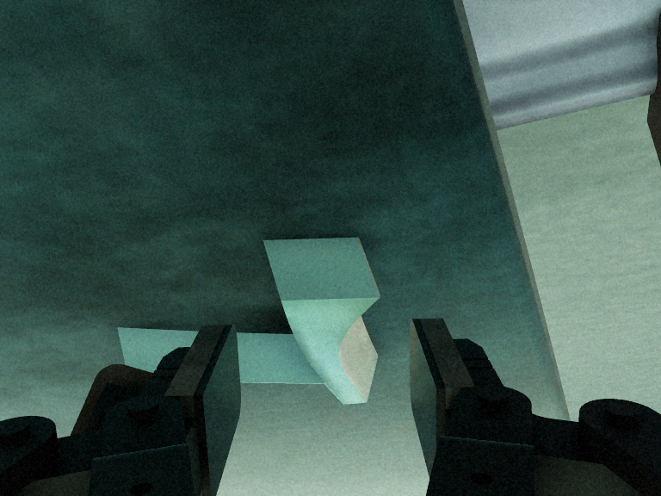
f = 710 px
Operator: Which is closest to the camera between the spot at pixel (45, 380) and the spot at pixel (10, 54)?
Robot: spot at pixel (10, 54)
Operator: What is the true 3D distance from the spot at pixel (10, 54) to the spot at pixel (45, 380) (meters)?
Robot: 0.153
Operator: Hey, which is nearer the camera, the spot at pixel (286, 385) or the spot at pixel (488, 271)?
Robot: spot at pixel (488, 271)
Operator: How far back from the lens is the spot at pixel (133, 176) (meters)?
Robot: 0.135
